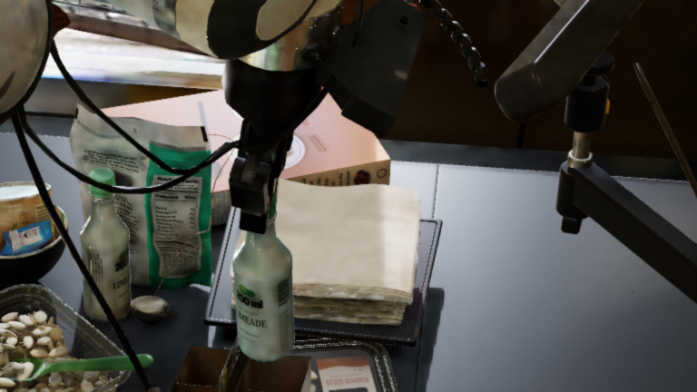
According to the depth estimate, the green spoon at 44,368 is 1.8 m from the camera.
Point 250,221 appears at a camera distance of 1.5 m.
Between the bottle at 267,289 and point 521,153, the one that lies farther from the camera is point 521,153.
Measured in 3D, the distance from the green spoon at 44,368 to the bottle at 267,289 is 0.3 m.
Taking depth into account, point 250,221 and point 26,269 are 0.5 m apart.
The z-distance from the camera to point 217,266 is 2.0 m.
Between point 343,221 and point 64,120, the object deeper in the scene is point 64,120.
